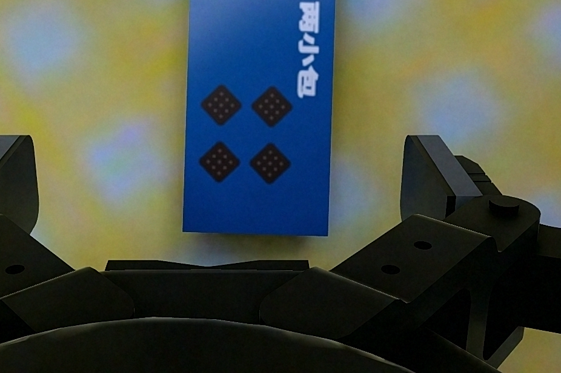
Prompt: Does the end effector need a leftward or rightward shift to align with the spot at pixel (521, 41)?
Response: I'd say right.

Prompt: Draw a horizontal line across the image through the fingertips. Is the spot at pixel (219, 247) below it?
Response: Yes.

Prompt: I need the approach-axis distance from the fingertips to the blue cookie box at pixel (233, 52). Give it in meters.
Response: Close to 0.065 m.

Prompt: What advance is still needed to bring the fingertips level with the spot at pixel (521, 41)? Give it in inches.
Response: 4.4 in along the approach axis.

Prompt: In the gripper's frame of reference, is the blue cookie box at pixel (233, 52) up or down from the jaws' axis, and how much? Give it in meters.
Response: It's 0.012 m up.

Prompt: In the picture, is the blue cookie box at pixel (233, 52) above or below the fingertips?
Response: The blue cookie box at pixel (233, 52) appears above the fingertips in the picture.

